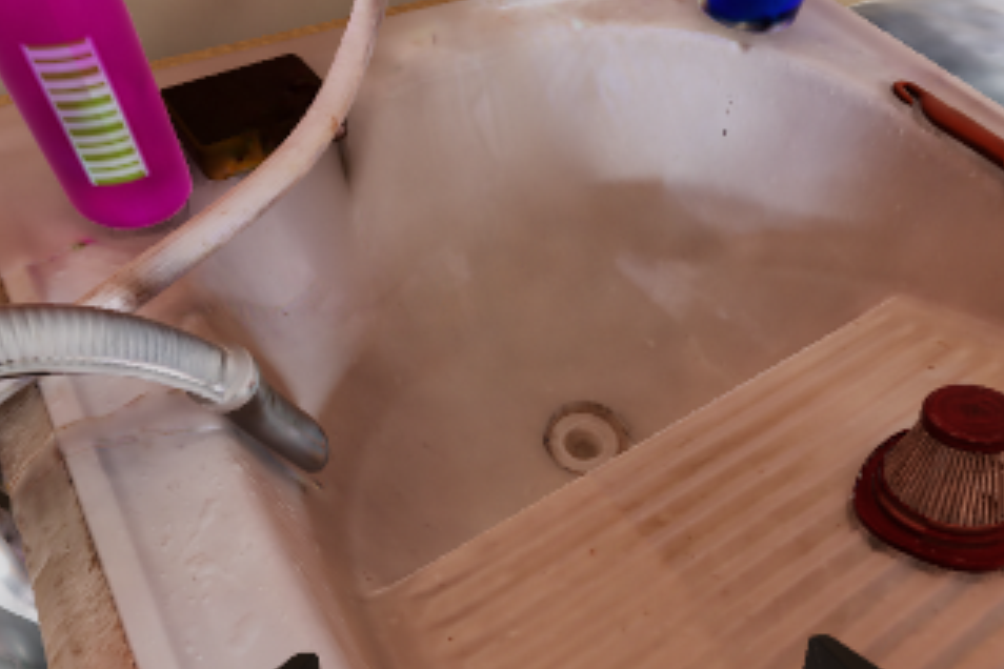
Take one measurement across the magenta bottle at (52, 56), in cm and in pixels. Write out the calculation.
True size ~ 6.5 cm
Edges: (3, 84), (129, 13)
Size in the image = sqrt((129 - 3)**2 + (84 - 13)**2) = 145 px
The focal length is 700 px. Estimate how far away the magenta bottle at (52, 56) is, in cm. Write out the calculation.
Depth = focal length * true size / size in the image = 700 * 6.5 / 145 = 31.4 cm
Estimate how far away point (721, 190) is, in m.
0.637
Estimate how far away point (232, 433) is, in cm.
34.0
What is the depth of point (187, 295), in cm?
37.4
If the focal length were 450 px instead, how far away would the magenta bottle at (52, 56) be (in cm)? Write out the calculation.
Depth = focal length * true size / size in the image = 450 * 6.5 / 145 = 20.2 cm
